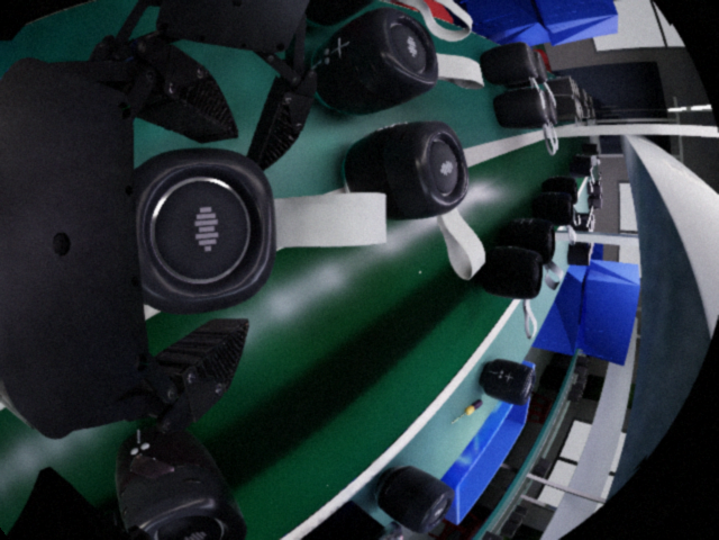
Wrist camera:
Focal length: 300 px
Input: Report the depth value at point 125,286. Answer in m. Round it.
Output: 0.06 m
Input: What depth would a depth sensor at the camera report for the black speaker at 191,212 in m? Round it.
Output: 0.16 m
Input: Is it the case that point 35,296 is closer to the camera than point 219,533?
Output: Yes
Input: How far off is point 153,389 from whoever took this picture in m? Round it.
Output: 0.09 m
